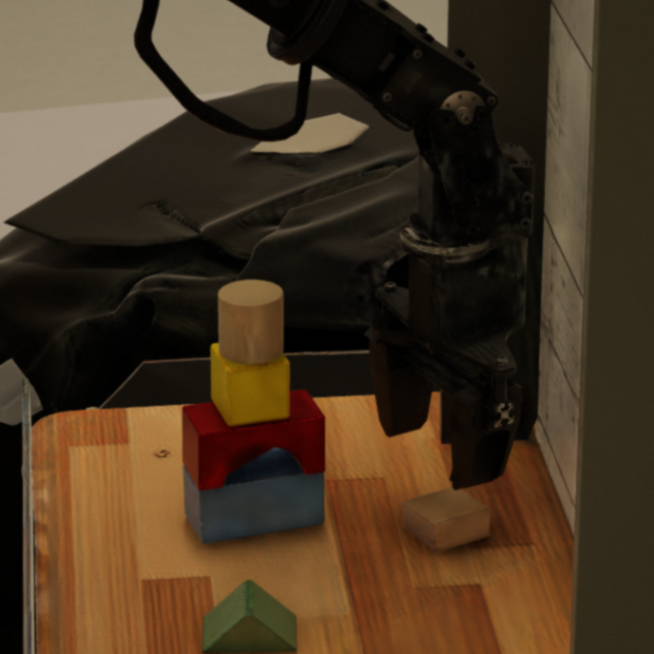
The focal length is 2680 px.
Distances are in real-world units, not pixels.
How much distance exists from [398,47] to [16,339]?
1.388ft

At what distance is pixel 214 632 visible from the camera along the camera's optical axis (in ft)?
3.741

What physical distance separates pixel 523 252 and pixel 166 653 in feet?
0.766

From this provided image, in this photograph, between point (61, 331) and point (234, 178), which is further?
point (234, 178)

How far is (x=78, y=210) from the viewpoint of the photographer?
1.545 meters

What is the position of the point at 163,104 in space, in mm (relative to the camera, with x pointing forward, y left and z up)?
(1882, 115, 157)

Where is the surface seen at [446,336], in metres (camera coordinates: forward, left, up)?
(1.169, -0.052, -0.004)

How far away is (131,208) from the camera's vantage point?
1.556m

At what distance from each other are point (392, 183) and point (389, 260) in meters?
0.124

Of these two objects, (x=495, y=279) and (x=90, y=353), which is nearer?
(x=495, y=279)

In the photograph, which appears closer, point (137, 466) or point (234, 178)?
point (137, 466)

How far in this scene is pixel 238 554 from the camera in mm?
1213

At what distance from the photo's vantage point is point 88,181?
1.599 meters

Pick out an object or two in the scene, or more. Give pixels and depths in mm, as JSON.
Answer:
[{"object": "yellow cube block", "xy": [240, 399], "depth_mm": 1193}, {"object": "red arch block", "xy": [211, 458], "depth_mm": 1200}, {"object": "natural wood cylinder", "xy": [240, 315], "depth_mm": 1179}, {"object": "natural wood block", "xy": [448, 507], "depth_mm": 1221}, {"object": "green triangular block", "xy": [232, 629], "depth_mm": 1131}]

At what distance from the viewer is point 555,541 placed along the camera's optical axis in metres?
1.222

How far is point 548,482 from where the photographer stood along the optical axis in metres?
1.273

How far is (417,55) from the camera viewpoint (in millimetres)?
1111

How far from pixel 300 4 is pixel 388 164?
0.565m
